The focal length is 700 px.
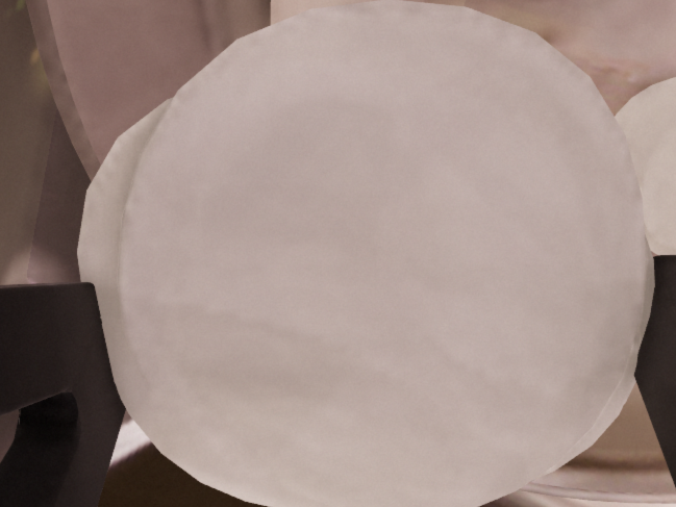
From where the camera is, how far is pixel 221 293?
0.227 feet

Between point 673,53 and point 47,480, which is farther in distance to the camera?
point 673,53

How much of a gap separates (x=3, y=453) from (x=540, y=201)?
0.955 feet

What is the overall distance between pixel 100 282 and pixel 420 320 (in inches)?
1.28

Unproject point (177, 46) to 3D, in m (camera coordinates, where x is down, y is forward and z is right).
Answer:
(-0.072, 0.246, -0.056)

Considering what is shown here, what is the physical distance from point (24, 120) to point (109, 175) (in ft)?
0.78

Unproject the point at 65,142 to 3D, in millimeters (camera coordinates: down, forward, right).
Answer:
(-48, 304, -116)

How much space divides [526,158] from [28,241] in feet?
1.04

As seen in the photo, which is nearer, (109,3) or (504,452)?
(504,452)

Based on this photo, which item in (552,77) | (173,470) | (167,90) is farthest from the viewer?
(173,470)

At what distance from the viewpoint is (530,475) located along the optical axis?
3.26 inches

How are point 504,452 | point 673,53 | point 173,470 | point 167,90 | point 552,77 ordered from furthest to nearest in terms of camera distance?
point 173,470 → point 167,90 → point 673,53 → point 504,452 → point 552,77

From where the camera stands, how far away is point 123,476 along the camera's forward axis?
12.05 inches

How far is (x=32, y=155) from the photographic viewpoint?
0.981ft

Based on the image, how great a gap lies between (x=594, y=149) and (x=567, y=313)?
1.8 centimetres

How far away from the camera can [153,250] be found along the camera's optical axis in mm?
66

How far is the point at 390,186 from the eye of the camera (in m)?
0.06

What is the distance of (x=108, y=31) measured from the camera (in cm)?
21.9

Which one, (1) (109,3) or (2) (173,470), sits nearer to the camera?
(1) (109,3)

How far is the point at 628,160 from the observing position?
0.206ft

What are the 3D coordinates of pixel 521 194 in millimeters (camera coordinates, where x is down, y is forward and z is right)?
(-5, 63, 17)

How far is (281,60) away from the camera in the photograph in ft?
0.18
